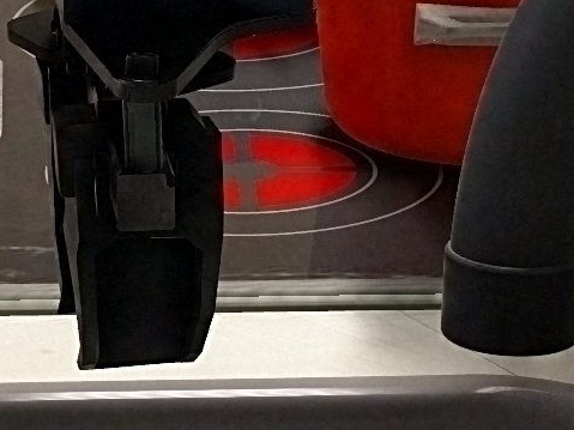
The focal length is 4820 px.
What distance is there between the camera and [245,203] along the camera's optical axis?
1.075 metres

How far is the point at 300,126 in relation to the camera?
3.696 feet

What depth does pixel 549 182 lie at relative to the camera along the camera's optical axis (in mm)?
755

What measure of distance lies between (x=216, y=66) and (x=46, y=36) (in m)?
0.036

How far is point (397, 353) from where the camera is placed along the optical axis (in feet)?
3.274

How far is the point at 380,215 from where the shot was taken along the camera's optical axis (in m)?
1.068

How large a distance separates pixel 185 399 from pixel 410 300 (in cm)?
7.8

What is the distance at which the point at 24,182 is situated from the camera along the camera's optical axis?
1.087m

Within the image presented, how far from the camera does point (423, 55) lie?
1085mm

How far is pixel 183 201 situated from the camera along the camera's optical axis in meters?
0.862

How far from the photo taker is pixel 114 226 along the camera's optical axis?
33.94 inches

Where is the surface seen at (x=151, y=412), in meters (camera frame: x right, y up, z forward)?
(-0.027, -0.039, 0.961)

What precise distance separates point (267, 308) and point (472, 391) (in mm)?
71

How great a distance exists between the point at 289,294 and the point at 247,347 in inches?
0.98

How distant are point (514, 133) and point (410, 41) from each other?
33.2cm

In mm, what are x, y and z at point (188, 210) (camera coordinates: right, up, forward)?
(-18, 1, 863)

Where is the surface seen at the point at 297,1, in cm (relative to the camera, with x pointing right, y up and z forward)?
(0.2, 3.8, 86.6)
